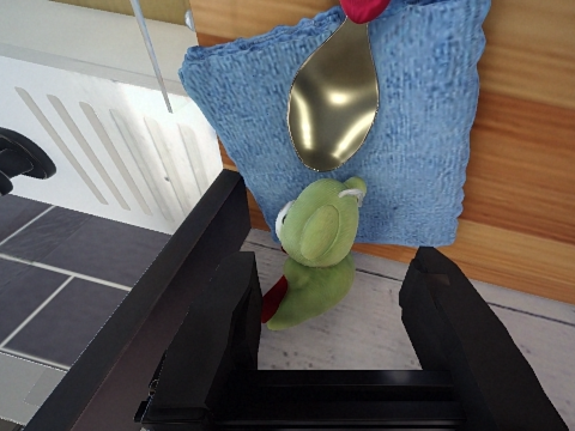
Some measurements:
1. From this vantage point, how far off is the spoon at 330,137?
0.095 meters
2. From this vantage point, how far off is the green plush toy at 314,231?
0.078 meters
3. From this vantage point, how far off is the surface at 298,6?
0.080 meters
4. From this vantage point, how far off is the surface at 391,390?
0.060 meters
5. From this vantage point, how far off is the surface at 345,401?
0.058 meters
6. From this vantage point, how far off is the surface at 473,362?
0.051 meters
